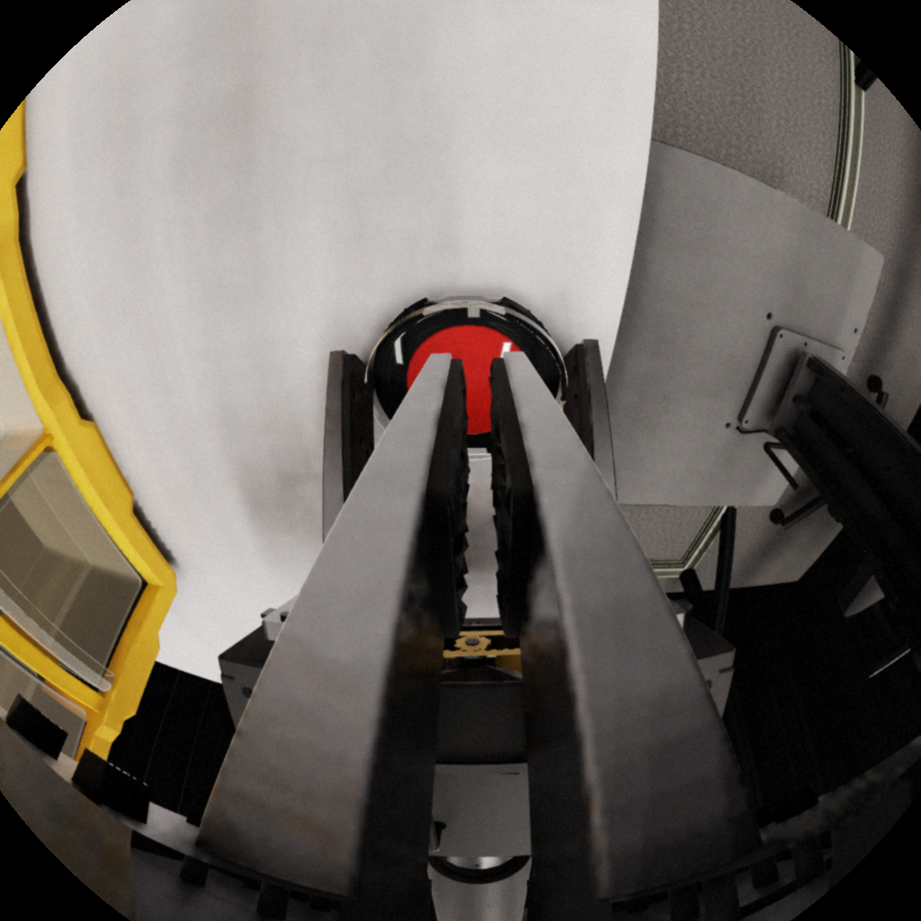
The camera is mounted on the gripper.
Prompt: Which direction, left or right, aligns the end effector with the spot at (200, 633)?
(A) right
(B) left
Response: (B)

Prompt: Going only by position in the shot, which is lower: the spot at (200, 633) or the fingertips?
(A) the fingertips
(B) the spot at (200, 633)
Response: (B)

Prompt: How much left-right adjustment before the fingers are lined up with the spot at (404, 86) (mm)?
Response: left by 20 millimeters

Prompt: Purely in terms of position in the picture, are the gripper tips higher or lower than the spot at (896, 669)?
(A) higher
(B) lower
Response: (A)

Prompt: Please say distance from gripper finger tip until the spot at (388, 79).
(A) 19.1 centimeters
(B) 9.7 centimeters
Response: (B)

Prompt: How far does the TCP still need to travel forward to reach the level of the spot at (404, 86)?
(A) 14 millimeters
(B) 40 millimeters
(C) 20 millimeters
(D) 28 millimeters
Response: (B)

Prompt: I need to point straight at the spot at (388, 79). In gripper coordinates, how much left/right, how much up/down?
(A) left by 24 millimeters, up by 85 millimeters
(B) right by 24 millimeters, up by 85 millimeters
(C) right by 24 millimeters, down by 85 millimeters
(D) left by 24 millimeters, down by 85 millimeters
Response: (A)

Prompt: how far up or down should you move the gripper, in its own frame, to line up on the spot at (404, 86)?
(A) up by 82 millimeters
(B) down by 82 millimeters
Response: (A)

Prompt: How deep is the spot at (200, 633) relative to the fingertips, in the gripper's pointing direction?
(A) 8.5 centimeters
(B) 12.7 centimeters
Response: (A)

